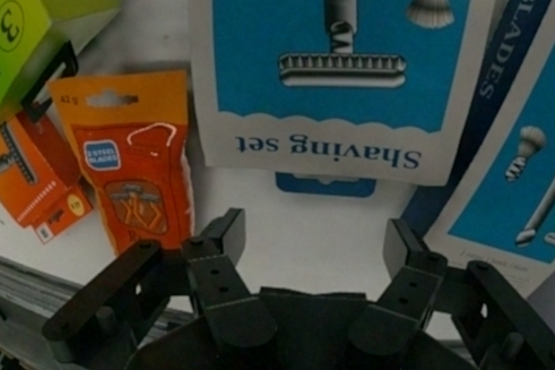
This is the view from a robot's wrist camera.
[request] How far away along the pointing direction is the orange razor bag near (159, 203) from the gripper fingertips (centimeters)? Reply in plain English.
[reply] The forward offset of the orange razor bag near (159, 203) from the gripper's fingertips along the tool axis is 1.8 cm.
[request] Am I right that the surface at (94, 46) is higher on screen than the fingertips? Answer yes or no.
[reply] Yes.
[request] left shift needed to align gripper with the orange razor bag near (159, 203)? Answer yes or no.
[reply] Yes
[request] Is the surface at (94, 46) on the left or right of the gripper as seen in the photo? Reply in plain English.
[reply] The lateral correction needed for the surface at (94, 46) is to the left.
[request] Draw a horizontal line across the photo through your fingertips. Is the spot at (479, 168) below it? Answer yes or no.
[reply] No.
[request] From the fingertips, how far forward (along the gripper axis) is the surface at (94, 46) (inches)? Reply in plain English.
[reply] The forward distance from the fingertips along the tool axis to the surface at (94, 46) is 0.4 in.
